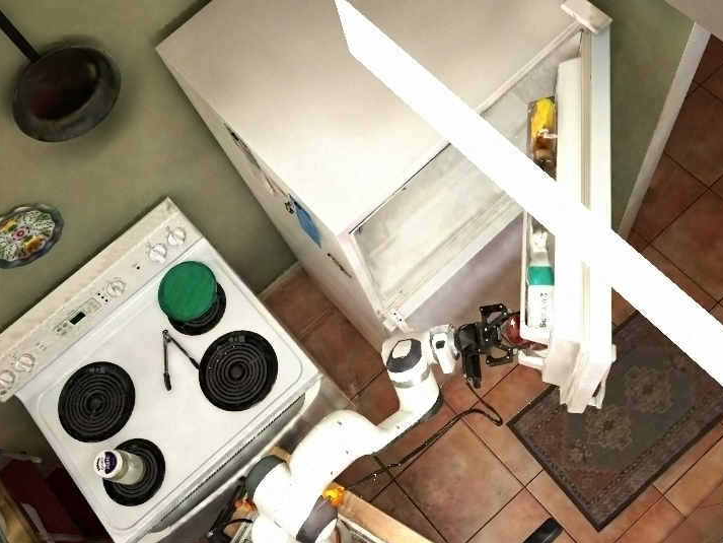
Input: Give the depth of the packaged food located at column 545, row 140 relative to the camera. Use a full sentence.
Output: The packaged food located at column 545, row 140 sits 1.75 meters from the camera.
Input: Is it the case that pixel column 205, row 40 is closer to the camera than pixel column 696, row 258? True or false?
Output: True
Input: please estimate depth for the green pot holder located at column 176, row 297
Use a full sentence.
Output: The green pot holder located at column 176, row 297 sits 2.44 meters from the camera.
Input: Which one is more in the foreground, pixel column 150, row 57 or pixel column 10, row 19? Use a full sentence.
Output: Weighing pixel column 150, row 57 against pixel column 10, row 19 for camera distance, the nearer is pixel column 10, row 19.
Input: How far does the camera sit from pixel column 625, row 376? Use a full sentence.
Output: Seen from the camera, pixel column 625, row 376 lies at a depth of 2.99 meters.
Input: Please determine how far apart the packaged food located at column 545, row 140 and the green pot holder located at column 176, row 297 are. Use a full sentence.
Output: From the packaged food located at column 545, row 140 to the green pot holder located at column 176, row 297 it is 1.27 meters.
